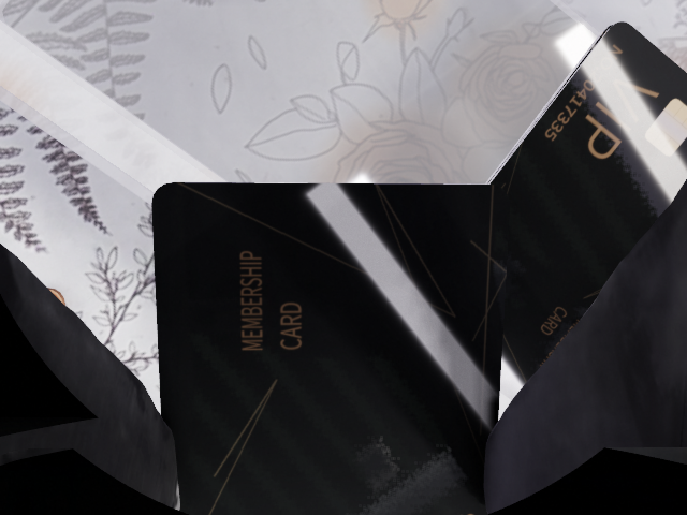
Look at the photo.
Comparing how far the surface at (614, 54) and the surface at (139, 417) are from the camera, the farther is the surface at (614, 54).
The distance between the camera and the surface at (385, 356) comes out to 9.6 centimetres.
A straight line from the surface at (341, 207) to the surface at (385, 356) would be 2.5 centimetres long.
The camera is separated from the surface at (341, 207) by 9.2 centimetres.
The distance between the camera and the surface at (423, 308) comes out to 9.5 centimetres.
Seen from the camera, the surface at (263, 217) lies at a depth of 9.1 centimetres.
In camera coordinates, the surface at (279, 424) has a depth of 9.7 centimetres.
